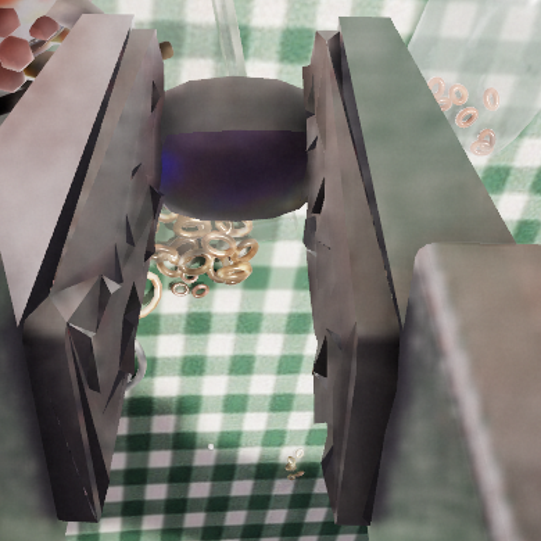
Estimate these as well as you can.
1. In this picture, how far from the camera is point (359, 476) (centimeters)? Use a full sentence.
The camera is separated from point (359, 476) by 4.2 centimeters.
2. In this picture, how far from the camera is point (504, 483) (centimeters)? Use a full sentence.
The camera is separated from point (504, 483) by 2.3 centimeters.
3. In this picture, how far from the camera is point (172, 124) (centimeters)? Use a full sentence.
The camera is separated from point (172, 124) by 6.6 centimeters.
4. In this picture, how far from the camera is point (298, 408) (centimeters)? Use a full sentence.
The camera is separated from point (298, 408) by 25.3 centimeters.
5. In this picture, how far from the camera is point (283, 9) (centimeters)? Use a full sentence.
The camera is separated from point (283, 9) by 17.4 centimeters.
6. In this picture, how far from the camera is point (150, 54) (centimeters)? Use a full sentence.
The camera is separated from point (150, 54) by 6.2 centimeters.
7. Tell me the distance between the camera and point (487, 203). Give it in centimeters. Use a full sentence.
The estimated depth of point (487, 203) from the camera is 4.4 centimeters.
